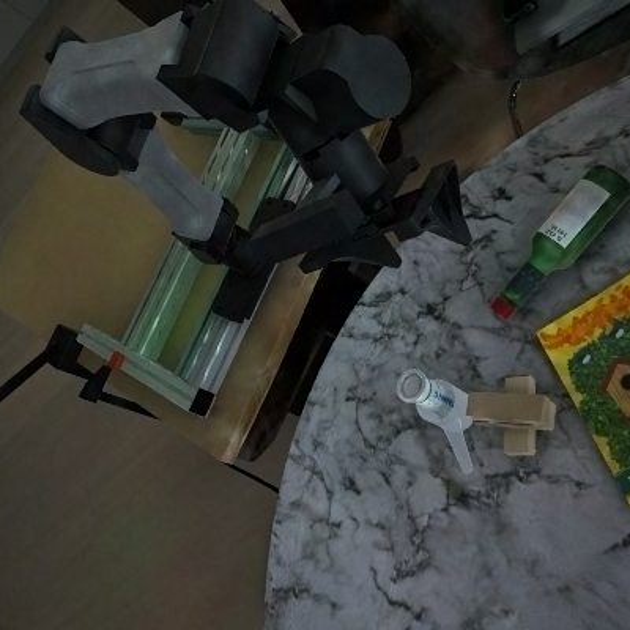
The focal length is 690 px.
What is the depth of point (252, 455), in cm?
104.7
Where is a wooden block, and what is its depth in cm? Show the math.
Position in the image: (517, 407)
Opposite edges: (466, 406), (549, 410)
Apparent size = √((549 - 466)² + (410 - 406)²) = 83 px
Physical size ≈ 7.8 cm
Depth = focal length × physical size / apparent size = 690 × 7.8 / 83 = 64.8 cm
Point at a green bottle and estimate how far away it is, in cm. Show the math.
Position in the image: (586, 205)
Opposite edges: (506, 302), (618, 172)
Apparent size = √((618 - 506)² + (302 - 172)²) = 172 px
Physical size ≈ 16.3 cm
Depth = focal length × physical size / apparent size = 690 × 16.3 / 172 = 65.4 cm
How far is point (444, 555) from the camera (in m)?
0.692
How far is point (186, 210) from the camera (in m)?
0.849
